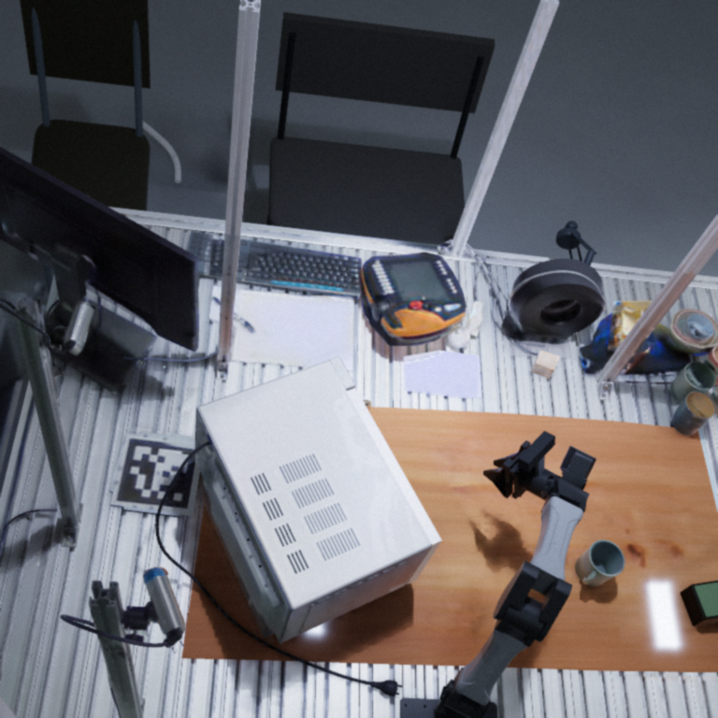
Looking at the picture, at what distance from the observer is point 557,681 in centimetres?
192.3

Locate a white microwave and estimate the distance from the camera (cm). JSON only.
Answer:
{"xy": [366, 526], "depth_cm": 174.6}

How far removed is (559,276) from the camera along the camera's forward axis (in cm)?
222.1

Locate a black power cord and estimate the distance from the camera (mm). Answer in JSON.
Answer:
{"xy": [384, 685], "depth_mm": 1843}

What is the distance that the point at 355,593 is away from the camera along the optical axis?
1.761 m

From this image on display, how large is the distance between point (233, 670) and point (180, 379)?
0.678 m

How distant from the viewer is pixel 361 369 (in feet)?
7.372

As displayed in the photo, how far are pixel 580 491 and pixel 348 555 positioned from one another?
45.4 cm

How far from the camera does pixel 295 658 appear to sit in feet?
6.080

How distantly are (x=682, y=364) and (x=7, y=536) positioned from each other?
1677mm

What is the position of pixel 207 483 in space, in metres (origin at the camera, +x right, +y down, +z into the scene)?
(-0.304, 0.250, 1.845)

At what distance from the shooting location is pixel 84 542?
75.48 inches

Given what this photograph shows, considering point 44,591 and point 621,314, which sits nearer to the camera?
point 44,591

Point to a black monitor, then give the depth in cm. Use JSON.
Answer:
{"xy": [155, 271], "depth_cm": 182.0}

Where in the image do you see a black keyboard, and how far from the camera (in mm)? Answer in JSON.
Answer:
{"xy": [279, 257], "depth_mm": 2361}

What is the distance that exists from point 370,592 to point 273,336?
2.338ft

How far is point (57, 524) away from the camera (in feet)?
6.327

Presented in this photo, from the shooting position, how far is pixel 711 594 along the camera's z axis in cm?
201.9

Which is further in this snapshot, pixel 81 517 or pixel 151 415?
pixel 151 415

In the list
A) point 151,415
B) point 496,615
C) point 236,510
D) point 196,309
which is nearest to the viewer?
point 496,615

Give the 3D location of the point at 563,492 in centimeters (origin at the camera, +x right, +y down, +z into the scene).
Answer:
(38.4, 25.0, 173.2)

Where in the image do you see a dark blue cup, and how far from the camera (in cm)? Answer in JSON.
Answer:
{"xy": [688, 418], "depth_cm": 223.9}
